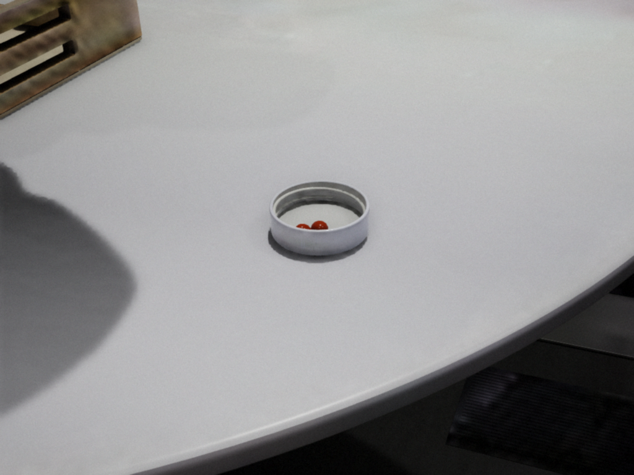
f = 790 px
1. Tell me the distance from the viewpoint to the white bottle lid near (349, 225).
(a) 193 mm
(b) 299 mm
b
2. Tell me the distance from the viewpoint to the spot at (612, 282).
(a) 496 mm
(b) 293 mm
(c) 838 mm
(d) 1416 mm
b
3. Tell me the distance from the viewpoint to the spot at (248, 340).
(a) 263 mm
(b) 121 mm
a
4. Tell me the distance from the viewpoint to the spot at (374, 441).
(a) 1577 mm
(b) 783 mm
a
